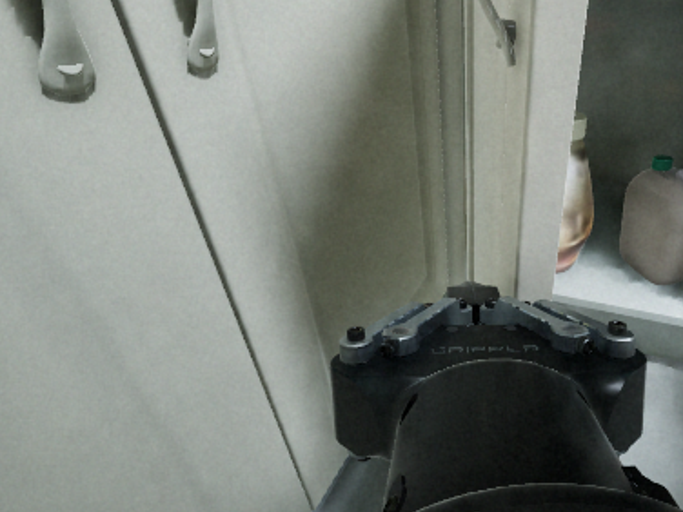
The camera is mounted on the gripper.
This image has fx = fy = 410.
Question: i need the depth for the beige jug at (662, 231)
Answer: 48.6 cm.

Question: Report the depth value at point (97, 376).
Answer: 23.6 cm.

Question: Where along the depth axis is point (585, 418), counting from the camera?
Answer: 7.0 cm.

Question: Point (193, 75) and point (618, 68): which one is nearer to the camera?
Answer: Point (193, 75).

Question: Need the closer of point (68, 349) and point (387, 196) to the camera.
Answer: Point (68, 349).

